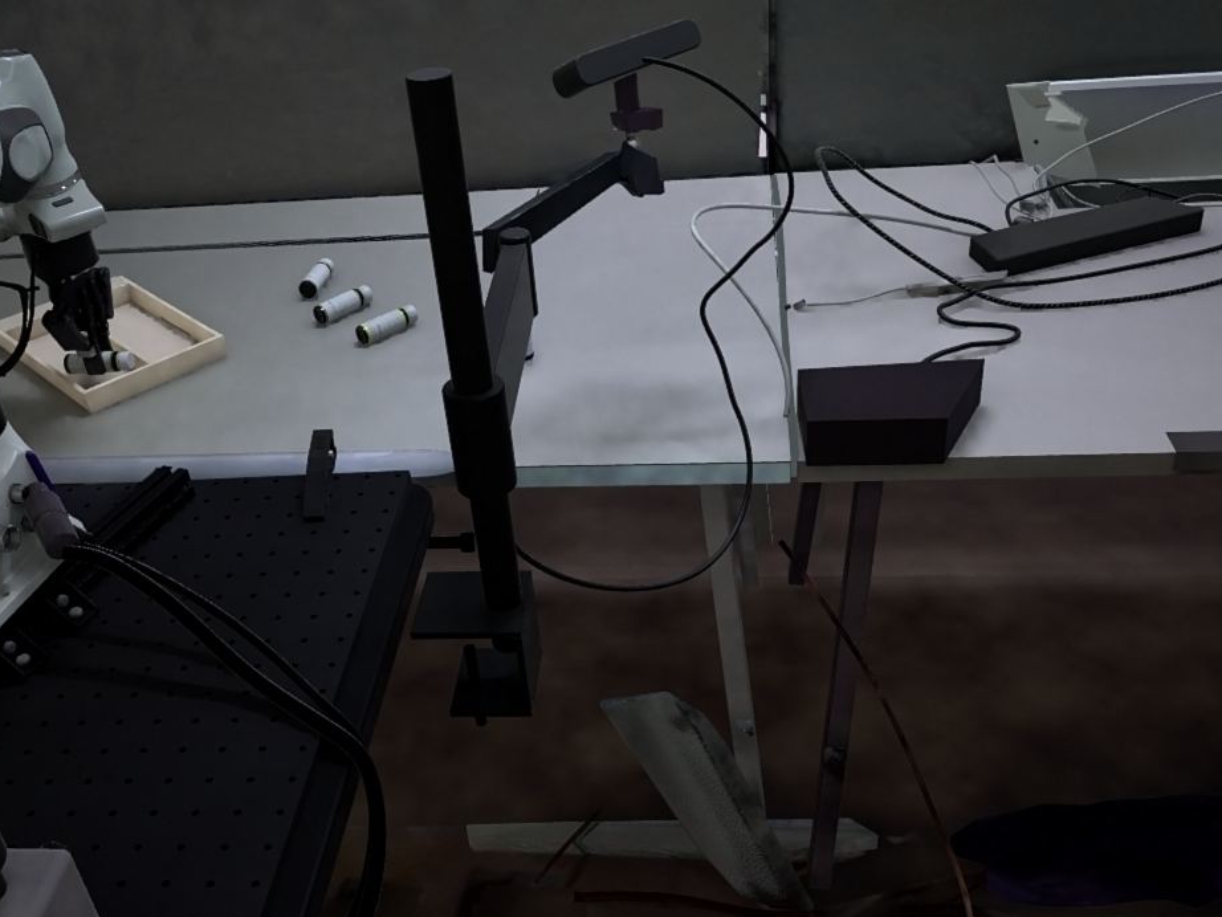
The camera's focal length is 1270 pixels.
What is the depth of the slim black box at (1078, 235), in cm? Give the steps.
True span ≈ 28.4 cm
Edges: (974, 260), (1196, 207)
Span in the image = √((1196 − 974)² + (260 − 207)²) = 228 px
Depth = focal length × true span / span in the image = 1270 × 28.4 / 228 = 158.2 cm
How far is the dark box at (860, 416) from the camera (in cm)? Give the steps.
True span ≈ 17.7 cm
Edges: (798, 420), (975, 410)
Span in the image = √((975 − 798)² + (420 − 410)²) = 177 px
Depth = focal length × true span / span in the image = 1270 × 17.7 / 177 = 127.0 cm
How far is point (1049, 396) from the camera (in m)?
1.27
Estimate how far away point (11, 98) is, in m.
1.25
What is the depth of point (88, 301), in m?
1.42
